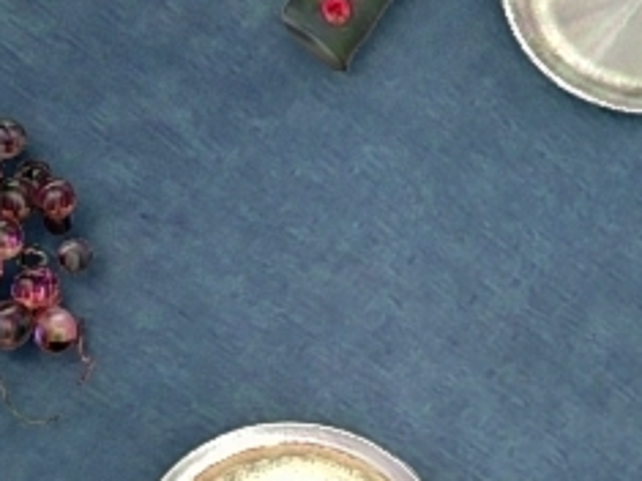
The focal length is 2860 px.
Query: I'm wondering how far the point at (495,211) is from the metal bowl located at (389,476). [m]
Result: 0.15m
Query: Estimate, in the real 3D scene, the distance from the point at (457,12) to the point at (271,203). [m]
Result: 0.12m
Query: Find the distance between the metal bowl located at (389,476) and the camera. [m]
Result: 1.19m
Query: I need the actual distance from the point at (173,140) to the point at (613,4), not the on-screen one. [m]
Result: 0.21m
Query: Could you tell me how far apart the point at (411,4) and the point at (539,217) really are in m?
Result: 0.12m
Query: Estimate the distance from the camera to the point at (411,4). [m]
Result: 1.30m
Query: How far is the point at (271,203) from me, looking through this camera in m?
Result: 1.28m
